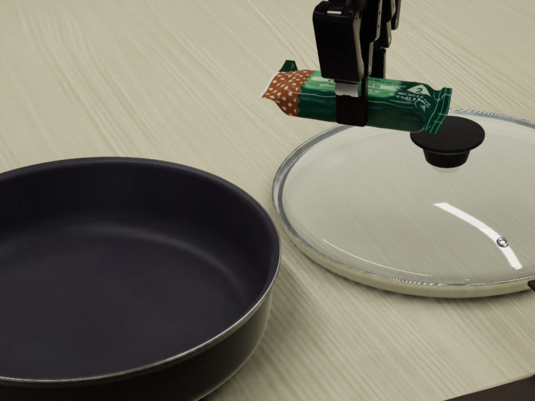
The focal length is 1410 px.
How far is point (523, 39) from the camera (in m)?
1.401
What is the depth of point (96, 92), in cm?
133.0
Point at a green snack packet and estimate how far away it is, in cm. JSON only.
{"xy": [390, 112], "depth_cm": 97.1}
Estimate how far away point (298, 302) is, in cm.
102.3
